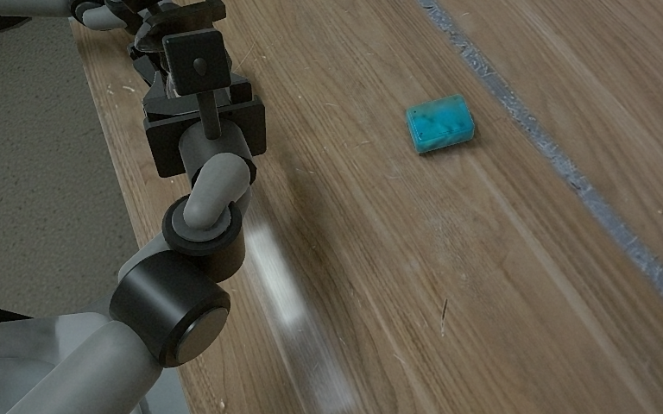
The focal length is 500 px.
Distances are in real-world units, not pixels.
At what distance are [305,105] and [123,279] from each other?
370 millimetres

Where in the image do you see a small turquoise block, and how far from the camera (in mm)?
(442, 114), 557 mm

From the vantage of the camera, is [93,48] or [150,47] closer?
[150,47]

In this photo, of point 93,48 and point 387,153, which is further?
point 93,48

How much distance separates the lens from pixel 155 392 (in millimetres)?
831

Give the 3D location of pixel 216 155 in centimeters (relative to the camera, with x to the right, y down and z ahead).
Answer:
(-9.2, -4.1, 39.6)

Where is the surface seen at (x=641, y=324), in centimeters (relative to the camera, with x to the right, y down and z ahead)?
(29.3, 11.1, 46.9)

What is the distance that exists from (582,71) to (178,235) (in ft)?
1.642

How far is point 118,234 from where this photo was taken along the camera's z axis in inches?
64.15

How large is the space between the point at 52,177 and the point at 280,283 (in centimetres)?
155.4

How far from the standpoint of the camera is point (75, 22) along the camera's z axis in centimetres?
77.1

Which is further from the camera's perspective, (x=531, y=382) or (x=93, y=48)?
(x=93, y=48)

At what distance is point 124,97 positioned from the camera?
27.29 inches

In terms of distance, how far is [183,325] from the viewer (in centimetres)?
31.3

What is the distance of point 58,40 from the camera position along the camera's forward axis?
2.043m

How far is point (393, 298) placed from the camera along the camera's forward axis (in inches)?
20.42

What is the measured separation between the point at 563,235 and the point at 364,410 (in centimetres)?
26.9

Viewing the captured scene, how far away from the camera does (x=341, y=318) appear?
52.0cm
